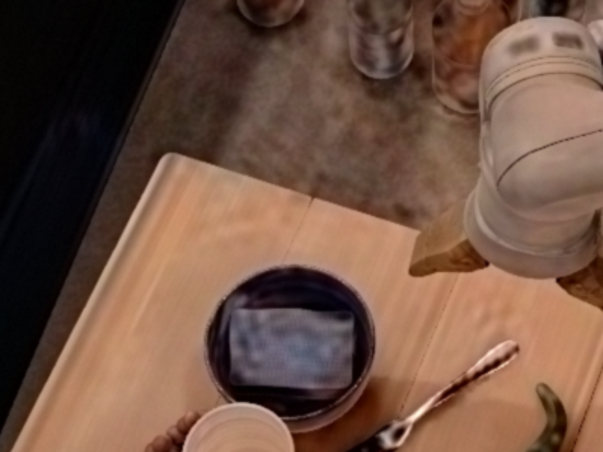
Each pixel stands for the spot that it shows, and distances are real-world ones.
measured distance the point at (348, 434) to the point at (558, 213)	0.47 metres.
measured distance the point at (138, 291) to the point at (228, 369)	0.13 metres.
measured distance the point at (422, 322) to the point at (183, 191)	0.26 metres.
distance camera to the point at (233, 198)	1.71 metres.
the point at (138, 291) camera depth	1.67 metres.
